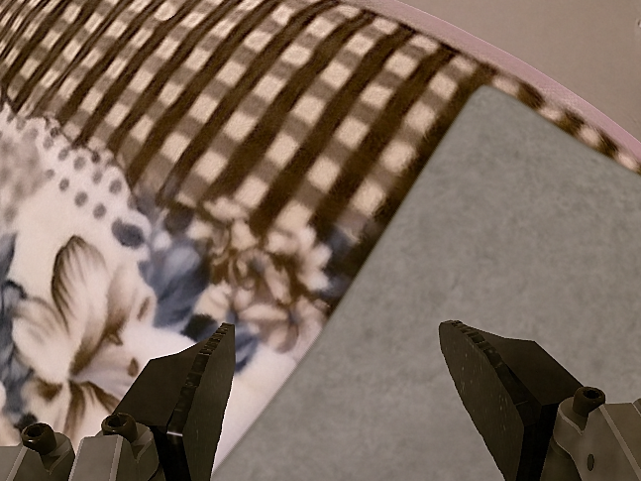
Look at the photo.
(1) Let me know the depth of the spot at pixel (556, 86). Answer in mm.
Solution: about 273 mm
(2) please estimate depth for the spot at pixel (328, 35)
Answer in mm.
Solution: about 287 mm
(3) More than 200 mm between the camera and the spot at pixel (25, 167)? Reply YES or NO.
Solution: YES
